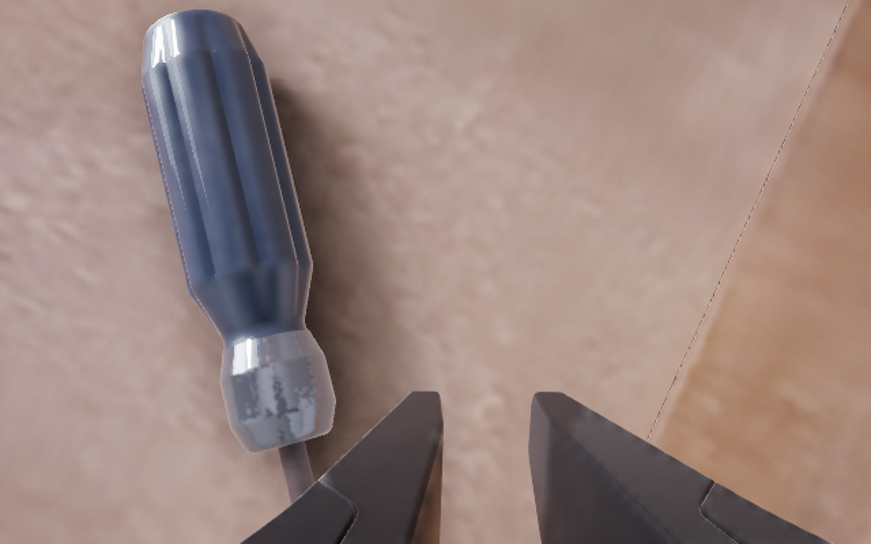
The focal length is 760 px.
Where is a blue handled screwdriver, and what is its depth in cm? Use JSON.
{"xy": [232, 147], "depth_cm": 15.8}
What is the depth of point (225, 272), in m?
0.152
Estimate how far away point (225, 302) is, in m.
0.155
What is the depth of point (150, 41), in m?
0.164
